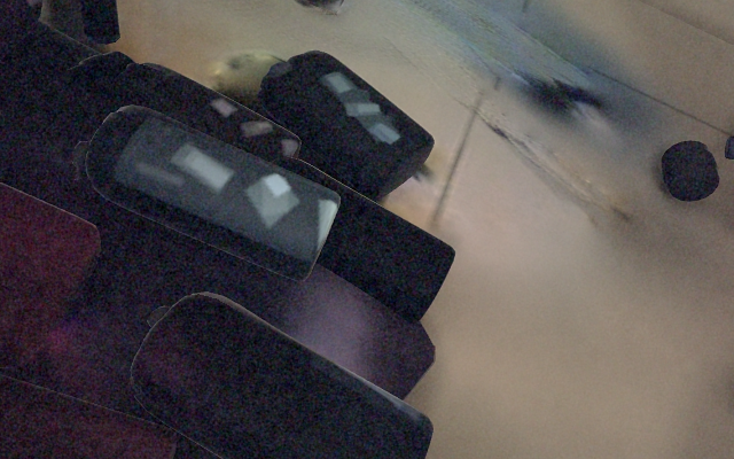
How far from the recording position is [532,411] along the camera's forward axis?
48.0cm

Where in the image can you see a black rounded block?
[392,155]

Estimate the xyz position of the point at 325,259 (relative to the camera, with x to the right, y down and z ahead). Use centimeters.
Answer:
(-2.9, 2.1, 44.4)

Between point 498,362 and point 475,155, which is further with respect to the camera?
point 475,155

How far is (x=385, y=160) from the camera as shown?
52.5 centimetres

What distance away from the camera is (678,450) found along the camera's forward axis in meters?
0.497

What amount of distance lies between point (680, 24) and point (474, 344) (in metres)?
0.746

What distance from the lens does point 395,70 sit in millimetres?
696

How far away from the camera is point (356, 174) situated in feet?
1.757

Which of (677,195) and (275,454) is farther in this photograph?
(677,195)

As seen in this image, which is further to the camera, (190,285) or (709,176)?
(709,176)

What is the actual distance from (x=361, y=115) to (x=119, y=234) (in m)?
0.227

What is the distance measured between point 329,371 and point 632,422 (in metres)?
0.291

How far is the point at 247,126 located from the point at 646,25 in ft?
2.336

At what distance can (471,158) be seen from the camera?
64.1 centimetres

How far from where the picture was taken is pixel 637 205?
0.672m

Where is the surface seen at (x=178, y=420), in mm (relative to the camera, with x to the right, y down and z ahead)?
(-93, 95, 316)

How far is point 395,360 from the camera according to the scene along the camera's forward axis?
423 mm
